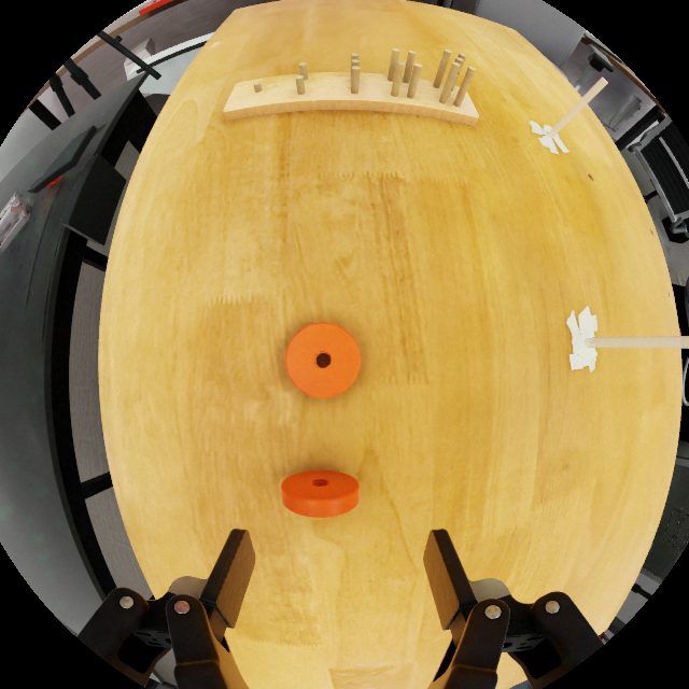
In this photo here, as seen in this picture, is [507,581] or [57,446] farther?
[57,446]

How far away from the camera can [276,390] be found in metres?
0.141

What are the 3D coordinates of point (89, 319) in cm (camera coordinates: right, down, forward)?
(-110.6, -11.0, 82.1)

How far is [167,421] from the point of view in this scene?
0.453ft

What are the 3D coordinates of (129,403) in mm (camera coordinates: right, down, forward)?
(-141, 39, 138)

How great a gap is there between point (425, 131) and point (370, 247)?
0.119m

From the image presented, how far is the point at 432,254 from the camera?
150mm

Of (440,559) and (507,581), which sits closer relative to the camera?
(440,559)

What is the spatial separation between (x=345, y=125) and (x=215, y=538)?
0.302m

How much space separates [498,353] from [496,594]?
127 mm

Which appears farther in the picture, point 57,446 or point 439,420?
point 57,446

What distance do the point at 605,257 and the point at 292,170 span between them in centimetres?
26.8

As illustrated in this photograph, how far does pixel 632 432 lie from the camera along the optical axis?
140 millimetres

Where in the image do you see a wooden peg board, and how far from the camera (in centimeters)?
(363, 95), 15.0 centimeters

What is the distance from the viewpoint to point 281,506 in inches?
5.30

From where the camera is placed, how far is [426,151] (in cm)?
15.8

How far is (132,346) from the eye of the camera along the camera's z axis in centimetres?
14.2

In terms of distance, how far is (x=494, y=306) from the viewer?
14.7 cm
